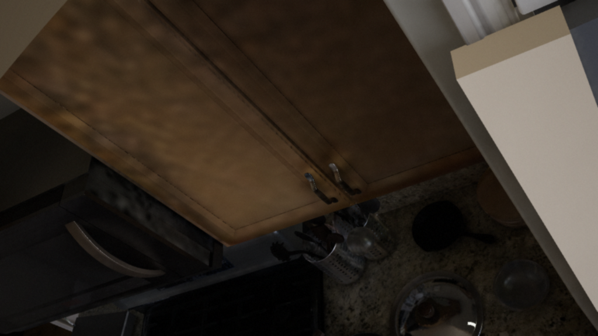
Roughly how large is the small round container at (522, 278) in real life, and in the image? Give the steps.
Actual size: about 13.7 cm
Edge pixels: (501, 304), (540, 266)
Apparent size = sqrt((540 - 501)^2 + (304 - 266)^2) = 54 px
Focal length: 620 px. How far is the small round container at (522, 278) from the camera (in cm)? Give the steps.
Distance from the camera = focal length * actual size / apparent size = 620 * 13.7 / 54 = 157.3 cm
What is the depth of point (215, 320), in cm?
214.2
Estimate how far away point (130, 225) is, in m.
1.30
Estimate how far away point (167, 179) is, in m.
1.30
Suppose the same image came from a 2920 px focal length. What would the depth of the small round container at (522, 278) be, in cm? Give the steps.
Distance from the camera = focal length * actual size / apparent size = 2920 * 13.7 / 54 = 740.8 cm
